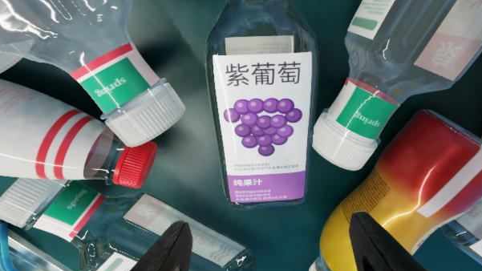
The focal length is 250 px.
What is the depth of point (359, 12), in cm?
14.6
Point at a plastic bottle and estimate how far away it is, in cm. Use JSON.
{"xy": [265, 88], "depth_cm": 11.7}
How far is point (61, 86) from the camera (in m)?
0.170
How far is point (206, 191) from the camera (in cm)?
21.8
